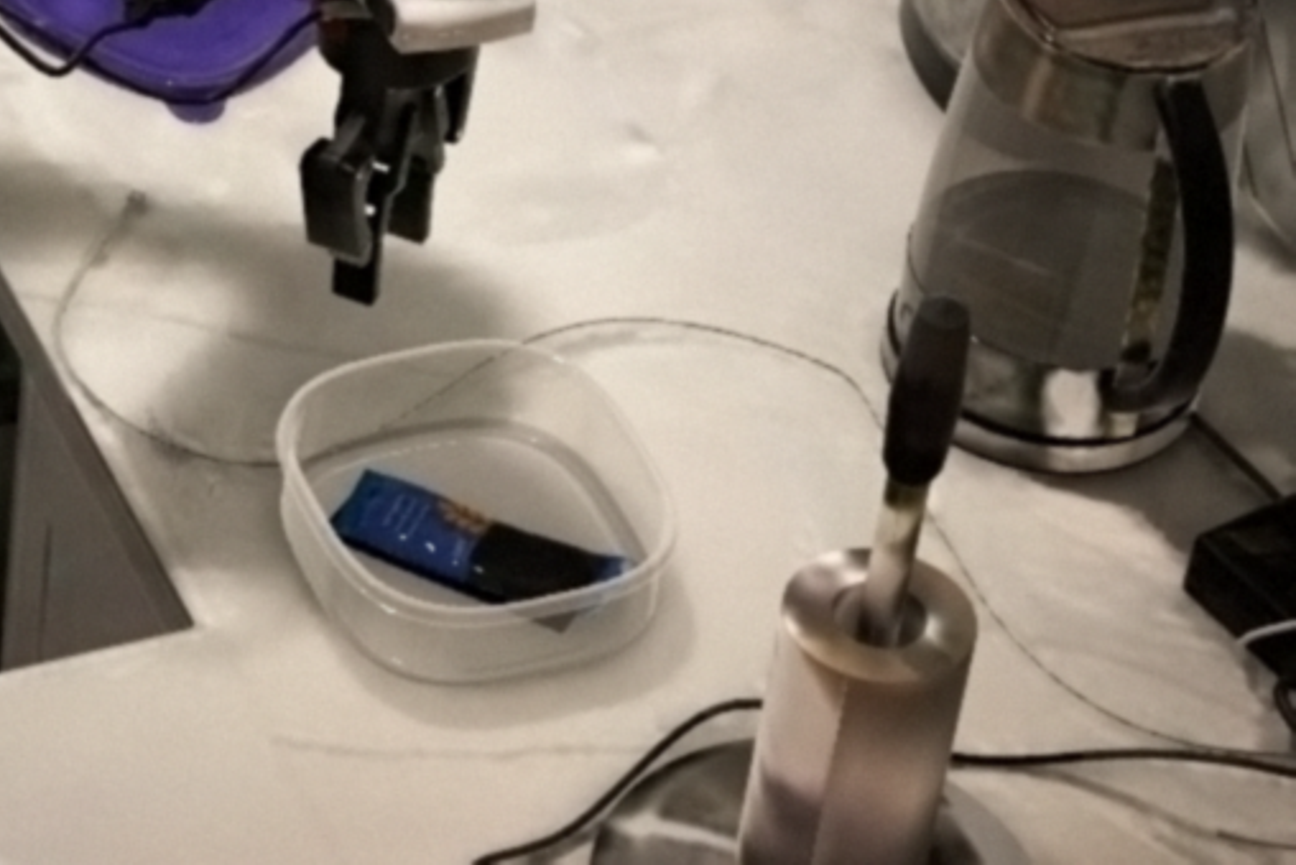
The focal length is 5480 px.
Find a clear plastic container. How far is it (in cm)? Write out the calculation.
Location: (406, 424)
Edge pixels: (293, 548), (662, 474)
Apparent size = sqrt((662 - 293)^2 + (548 - 474)^2) = 376 px
Actual size: about 17.4 cm
Depth = focal length * actual size / apparent size = 5480 * 17.4 / 376 = 253.6 cm
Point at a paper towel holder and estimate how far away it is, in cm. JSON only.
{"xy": [932, 384], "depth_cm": 218.2}
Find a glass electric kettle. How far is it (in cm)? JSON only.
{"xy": [1105, 52], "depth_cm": 250.5}
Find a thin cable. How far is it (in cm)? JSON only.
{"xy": [57, 325], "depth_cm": 264.0}
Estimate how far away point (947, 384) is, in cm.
218.3
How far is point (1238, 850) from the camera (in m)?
2.451
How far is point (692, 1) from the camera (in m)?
2.901
